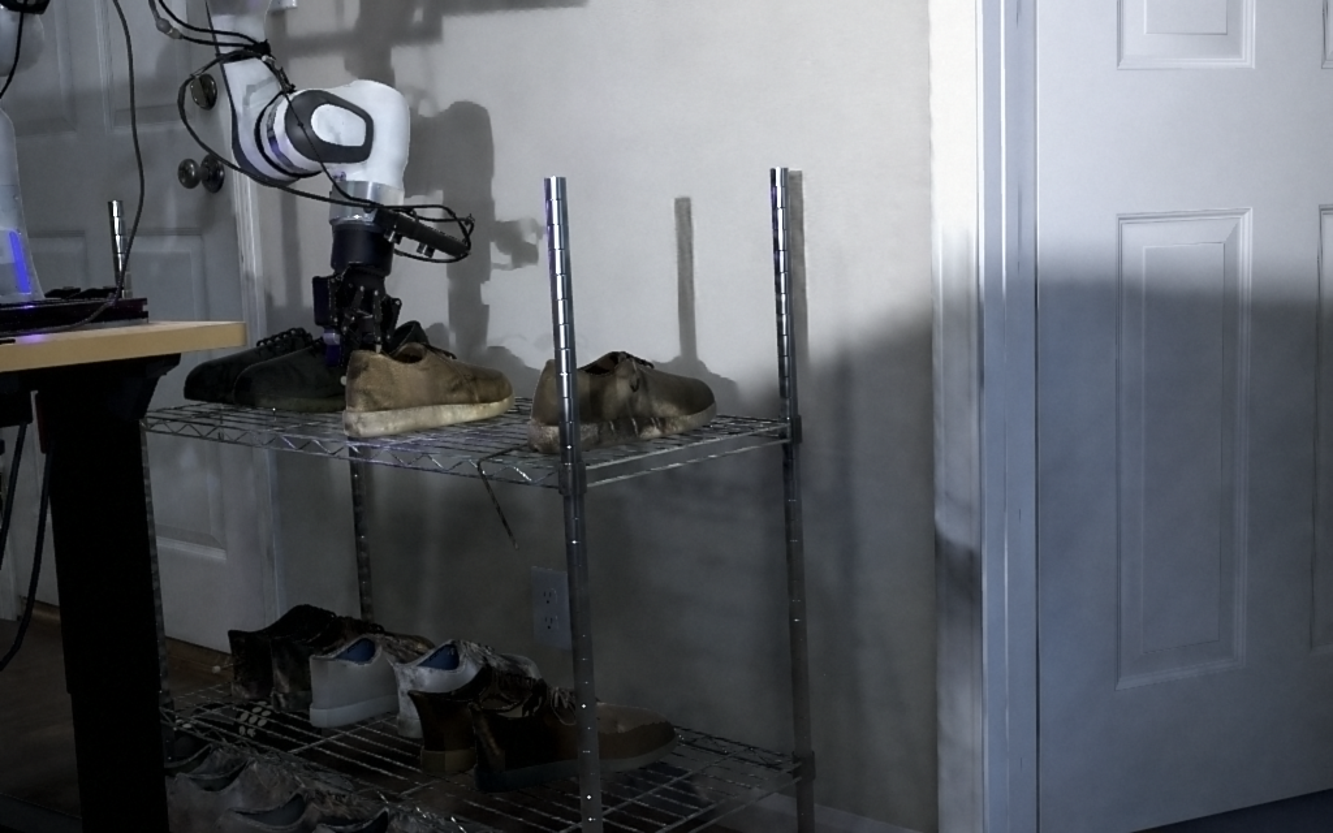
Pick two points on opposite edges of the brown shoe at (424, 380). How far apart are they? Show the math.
Real size: about 11.1 cm
Endpoints: (419, 343), (431, 428)
Size in pixels = sqrt((431 - 419)^2 + (428 - 343)^2) = 86 px
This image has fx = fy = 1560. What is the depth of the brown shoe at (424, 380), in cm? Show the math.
Distance from the camera = focal length * real size / size in pixels = 1560 * 11.1 / 86 = 201.3 cm
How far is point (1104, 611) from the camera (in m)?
1.971
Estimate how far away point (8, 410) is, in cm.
182.6
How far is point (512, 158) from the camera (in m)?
2.254
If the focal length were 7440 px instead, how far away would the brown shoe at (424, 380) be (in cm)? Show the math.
Distance from the camera = focal length * real size / size in pixels = 7440 * 11.1 / 86 = 960.3 cm
